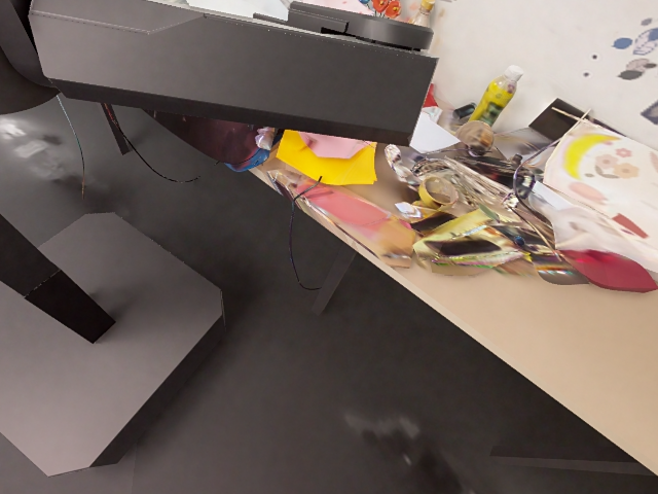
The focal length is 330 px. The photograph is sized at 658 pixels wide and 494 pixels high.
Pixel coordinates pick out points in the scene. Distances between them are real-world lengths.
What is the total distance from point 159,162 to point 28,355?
1.018 meters

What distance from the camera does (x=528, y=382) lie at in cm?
142.5

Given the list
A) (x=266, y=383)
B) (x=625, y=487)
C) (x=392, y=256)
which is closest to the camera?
(x=392, y=256)

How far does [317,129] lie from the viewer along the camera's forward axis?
1.069 ft

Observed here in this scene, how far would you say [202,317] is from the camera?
1016 millimetres

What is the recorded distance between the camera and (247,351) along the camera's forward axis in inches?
48.52

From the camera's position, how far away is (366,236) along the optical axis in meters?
0.678

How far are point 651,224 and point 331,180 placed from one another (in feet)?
2.401

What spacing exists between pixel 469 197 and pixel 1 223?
0.908 metres

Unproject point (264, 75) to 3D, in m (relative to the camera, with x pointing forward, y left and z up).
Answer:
(0.279, 0.055, 0.146)

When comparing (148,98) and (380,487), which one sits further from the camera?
(380,487)

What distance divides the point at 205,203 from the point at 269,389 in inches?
34.48

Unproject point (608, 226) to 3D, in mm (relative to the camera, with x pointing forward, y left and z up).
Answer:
(809, -649, 47)

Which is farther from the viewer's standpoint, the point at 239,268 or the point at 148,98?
the point at 239,268

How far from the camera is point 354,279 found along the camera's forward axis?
1.492 m

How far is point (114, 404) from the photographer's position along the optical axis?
2.792 feet

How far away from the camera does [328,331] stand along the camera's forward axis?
134.2 centimetres
